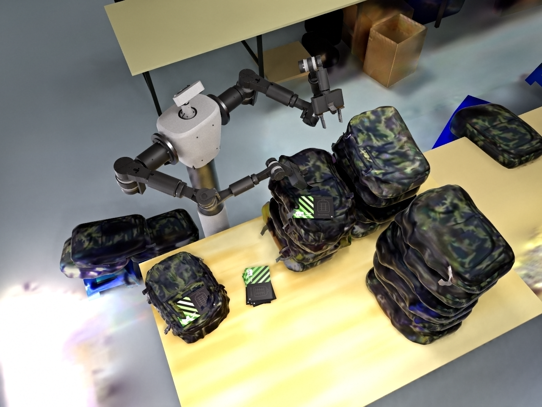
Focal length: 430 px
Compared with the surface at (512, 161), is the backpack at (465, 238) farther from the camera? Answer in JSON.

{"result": false}

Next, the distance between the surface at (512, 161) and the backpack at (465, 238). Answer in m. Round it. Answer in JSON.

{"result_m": 1.3}

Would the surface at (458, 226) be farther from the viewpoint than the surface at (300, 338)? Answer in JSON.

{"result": false}

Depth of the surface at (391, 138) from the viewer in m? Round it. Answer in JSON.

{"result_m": 2.3}

